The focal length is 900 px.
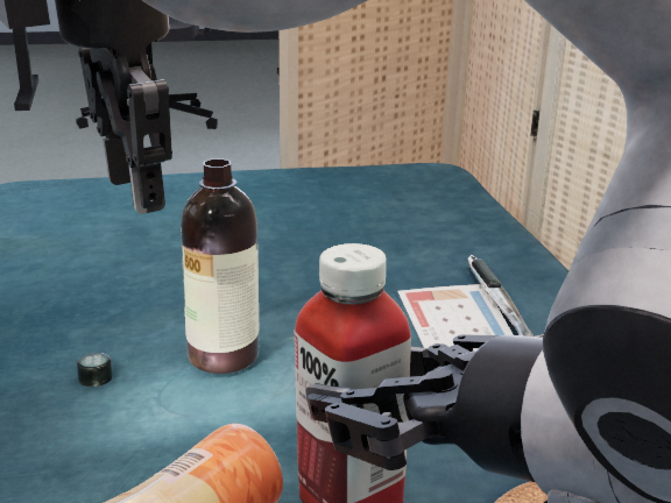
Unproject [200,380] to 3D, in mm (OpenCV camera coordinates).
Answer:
(-120, 115, 804)

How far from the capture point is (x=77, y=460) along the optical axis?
69.6cm

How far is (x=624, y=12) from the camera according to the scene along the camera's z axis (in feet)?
1.061

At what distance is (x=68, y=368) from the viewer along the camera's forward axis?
0.820 m

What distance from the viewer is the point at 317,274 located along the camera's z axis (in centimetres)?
101.1

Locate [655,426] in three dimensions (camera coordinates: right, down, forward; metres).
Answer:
(0.108, 0.059, 0.300)

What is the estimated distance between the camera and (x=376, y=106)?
1.555 metres

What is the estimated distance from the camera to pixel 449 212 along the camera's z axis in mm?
1193

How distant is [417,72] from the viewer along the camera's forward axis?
1619 mm

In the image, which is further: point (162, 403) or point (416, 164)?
point (416, 164)

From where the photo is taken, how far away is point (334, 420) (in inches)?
19.71

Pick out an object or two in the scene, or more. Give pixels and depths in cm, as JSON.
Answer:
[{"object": "silver ladle", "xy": [478, 263], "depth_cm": 100.4}, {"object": "dark brown bottle", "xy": [230, 241], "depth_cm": 75.8}]

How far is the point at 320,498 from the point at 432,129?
3.952ft

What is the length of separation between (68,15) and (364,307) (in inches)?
11.08

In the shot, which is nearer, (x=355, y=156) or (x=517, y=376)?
(x=517, y=376)

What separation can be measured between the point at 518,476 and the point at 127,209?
0.838 m

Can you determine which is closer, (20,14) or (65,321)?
(20,14)

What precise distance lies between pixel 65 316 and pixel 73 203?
1.079 feet
